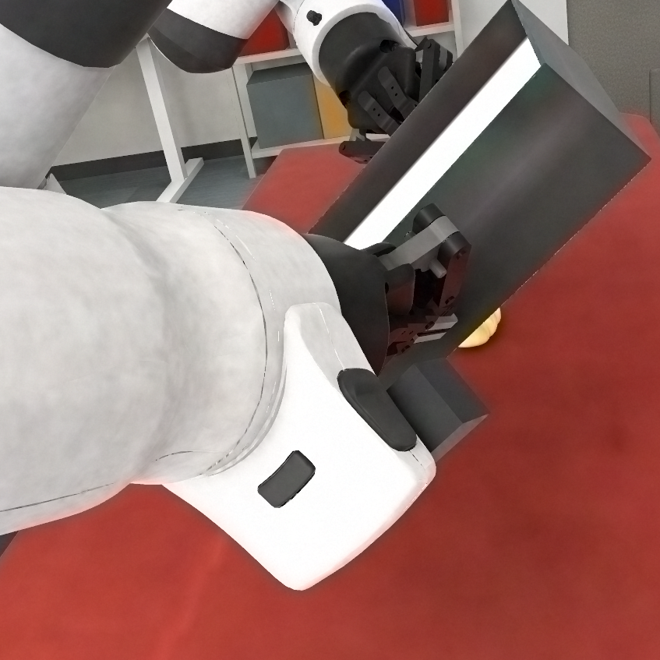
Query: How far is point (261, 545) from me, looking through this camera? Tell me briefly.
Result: That's 28.8 centimeters.
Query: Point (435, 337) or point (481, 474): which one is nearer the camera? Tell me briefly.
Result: That's point (435, 337).
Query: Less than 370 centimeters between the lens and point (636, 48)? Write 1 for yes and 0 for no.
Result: 1
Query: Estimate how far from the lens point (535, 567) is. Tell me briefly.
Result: It's roughly 55.4 centimeters from the lens.
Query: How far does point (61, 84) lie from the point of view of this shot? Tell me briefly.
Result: Somewhere near 23.1 centimeters.
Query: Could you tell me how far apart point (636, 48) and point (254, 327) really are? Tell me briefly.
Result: Roughly 219.6 centimeters in a straight line.
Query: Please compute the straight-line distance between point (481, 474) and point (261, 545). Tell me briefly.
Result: It comes to 38.5 centimeters.
